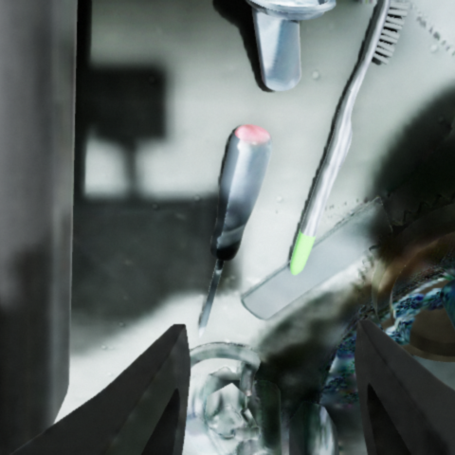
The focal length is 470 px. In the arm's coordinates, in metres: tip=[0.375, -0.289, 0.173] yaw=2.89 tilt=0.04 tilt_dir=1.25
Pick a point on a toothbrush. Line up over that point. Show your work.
Toothbrush: at (337, 142)
Going straight down, the gripper lands at: (268, 102)
Gap right in the picture ≈ 0.040 m
Gap up in the picture ≈ -0.021 m
Picture right, in the arm's axes = (cos(yaw), sin(yaw)) = (cos(2.89), sin(2.89)) = (-0.969, 0.249)
Picture up, in the arm's axes = (-sin(yaw), cos(yaw)) = (-0.249, -0.969)
Move = gap right × picture right + gap up × picture up = 0.040 × (-0.969, 0.249) + (-0.021) × (-0.249, -0.969) = (-0.034, 0.030) m
Target = tip + move = (0.375, -0.289) + (-0.034, 0.030) = (0.341, -0.259) m
Length of the move = √((-0.034)² + 0.030²) = 0.045 m
Lined up before moving (within 0.02 m)? 0.045 ≥ 0.02, so no
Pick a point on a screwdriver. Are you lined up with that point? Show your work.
Screwdriver: at (248, 147)
Going straight down, the gripper lands at: (268, 102)
Gap right in the picture ≈ -0.012 m
Gap up in the picture ≈ -0.019 m
Picture right, in the arm's axes = (cos(yaw), sin(yaw)) = (cos(2.89), sin(2.89)) = (-0.969, 0.249)
Picture up, in the arm's axes = (-sin(yaw), cos(yaw)) = (-0.249, -0.969)
Move = gap right × picture right + gap up × picture up = -0.012 × (-0.969, 0.249) + (-0.019) × (-0.249, -0.969) = (0.016, 0.015) m
Target = tip + move = (0.375, -0.289) + (0.016, 0.015) = (0.391, -0.274) m
Length of the move = √(0.016² + 0.015²) = 0.022 m
Lined up (within 0.02 m)? 0.022 ≥ 0.02, so no
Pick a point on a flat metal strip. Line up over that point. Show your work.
Flat metal strip: at (349, 237)
Going straight down, the gripper lands at: (268, 102)
Gap right in the picture ≈ 0.053 m
Gap up in the picture ≈ -0.095 m
Picture right, in the arm's axes = (cos(yaw), sin(yaw)) = (cos(2.89), sin(2.89)) = (-0.969, 0.249)
Picture up, in the arm's axes = (-sin(yaw), cos(yaw)) = (-0.249, -0.969)
Move = gap right × picture right + gap up × picture up = 0.053 × (-0.969, 0.249) + (-0.095) × (-0.249, -0.969) = (-0.028, 0.105) m
Target = tip + move = (0.375, -0.289) + (-0.028, 0.105) = (0.347, -0.184) m
Length of the move = √((-0.028)² + 0.105²) = 0.109 m
Lined up before moving (within 0.02 m)? 0.109 ≥ 0.02, so no
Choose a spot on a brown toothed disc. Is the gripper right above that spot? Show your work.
Brown toothed disc: at (442, 309)
Going straight down, the gripper lands at: (268, 102)
Gap right in the picture ≈ 0.127 m
Gap up in the picture ≈ -0.156 m
Picture right, in the arm's axes = (cos(yaw), sin(yaw)) = (cos(2.89), sin(2.89)) = (-0.969, 0.249)
Picture up, in the arm's axes = (-sin(yaw), cos(yaw)) = (-0.249, -0.969)
Move = gap right × picture right + gap up × picture up = 0.127 × (-0.969, 0.249) + (-0.156) × (-0.249, -0.969) = (-0.084, 0.183) m
Target = tip + move = (0.375, -0.289) + (-0.084, 0.183) = (0.291, -0.106) m
Length of the move = √((-0.084)² + 0.183²) = 0.201 m
Lined up (within 0.02 m)? 0.201 ≥ 0.02, so no
